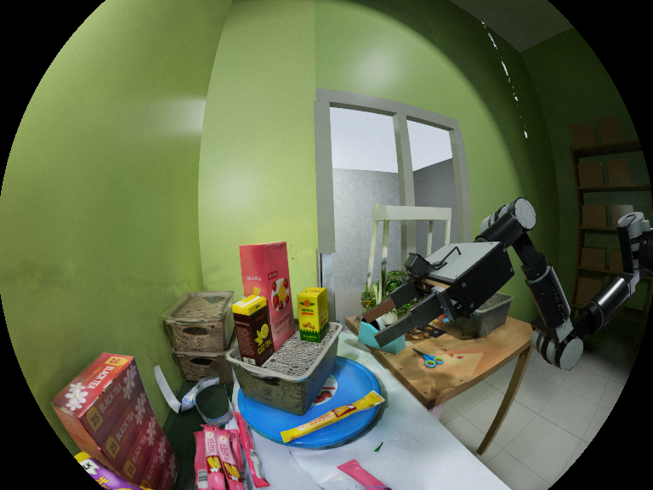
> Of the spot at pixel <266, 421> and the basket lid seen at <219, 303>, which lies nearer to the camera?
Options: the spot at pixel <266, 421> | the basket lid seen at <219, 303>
the spot at pixel <266, 421>
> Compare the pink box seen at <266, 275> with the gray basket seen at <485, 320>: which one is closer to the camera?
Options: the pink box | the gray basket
the pink box
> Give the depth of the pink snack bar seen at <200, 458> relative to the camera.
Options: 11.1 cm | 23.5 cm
23.5 cm
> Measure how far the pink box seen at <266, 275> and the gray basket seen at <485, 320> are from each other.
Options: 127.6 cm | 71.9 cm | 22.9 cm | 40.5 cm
71.9 cm
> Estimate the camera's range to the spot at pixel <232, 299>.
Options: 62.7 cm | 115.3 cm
62.7 cm
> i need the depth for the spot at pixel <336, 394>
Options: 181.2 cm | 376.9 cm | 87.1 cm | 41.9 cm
41.9 cm
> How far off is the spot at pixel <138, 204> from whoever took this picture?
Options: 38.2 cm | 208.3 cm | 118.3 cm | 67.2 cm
38.2 cm
